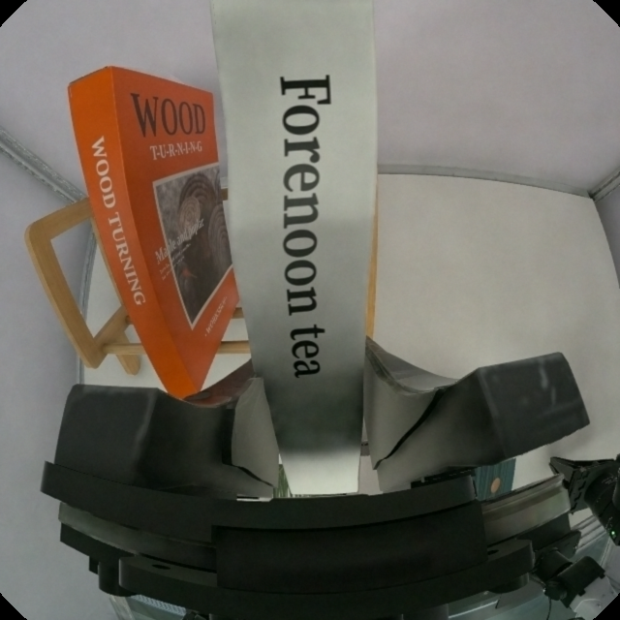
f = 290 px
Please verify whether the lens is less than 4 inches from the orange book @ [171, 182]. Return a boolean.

false

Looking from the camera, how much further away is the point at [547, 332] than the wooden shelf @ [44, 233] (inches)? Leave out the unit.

6.1

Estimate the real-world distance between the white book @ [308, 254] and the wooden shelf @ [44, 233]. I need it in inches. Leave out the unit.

13.1

